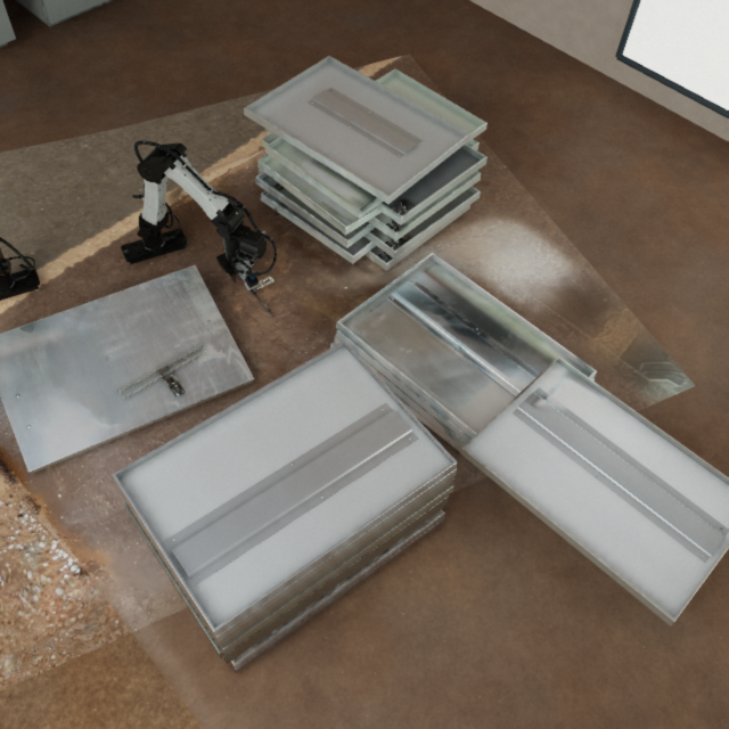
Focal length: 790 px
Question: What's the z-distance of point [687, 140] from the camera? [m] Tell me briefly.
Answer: Depth: 2.98 m.

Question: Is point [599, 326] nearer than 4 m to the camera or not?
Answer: Yes

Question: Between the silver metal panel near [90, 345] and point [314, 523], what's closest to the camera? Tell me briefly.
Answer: Point [314, 523], it seems.

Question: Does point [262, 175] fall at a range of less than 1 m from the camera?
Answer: No

